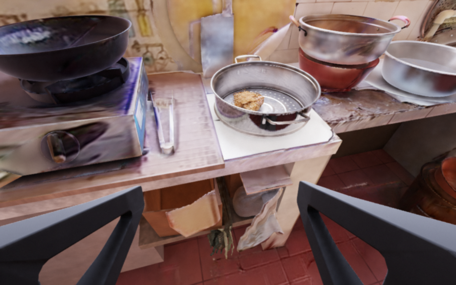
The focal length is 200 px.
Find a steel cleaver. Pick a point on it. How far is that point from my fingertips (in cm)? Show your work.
Where the fingertips would meet: pixel (220, 193), depth ~ 11.5 cm
Steel cleaver: pixel (217, 44), depth ~ 70.2 cm
Ahead = object depth - fingertip depth = 70.2 - 11.5 = 58.7 cm
Right of the fingertips ~ -3.2 cm
Down from the fingertips ~ -37.3 cm
Straight-line distance = sqrt(ahead**2 + right**2 + down**2) = sqrt(58.7**2 + (-3.2)**2 + (-37.3)**2) = 69.6 cm
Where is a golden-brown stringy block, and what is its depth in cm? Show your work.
Location: (239, 100)
Opposite edges: (233, 94), (262, 104)
Span in the image = sqrt((262 - 233)**2 + (104 - 94)**2) = 31 px
Actual span ~ 9.9 cm
Distance from the camera = focal length * actual span / span in the image = 200 * 9.9 / 31 = 63.9 cm
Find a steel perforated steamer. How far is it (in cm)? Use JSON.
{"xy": [267, 79], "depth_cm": 69.5}
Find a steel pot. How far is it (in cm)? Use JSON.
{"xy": [350, 41], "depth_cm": 56.0}
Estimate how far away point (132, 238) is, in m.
0.102
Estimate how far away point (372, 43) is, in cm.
55.9
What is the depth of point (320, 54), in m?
0.621
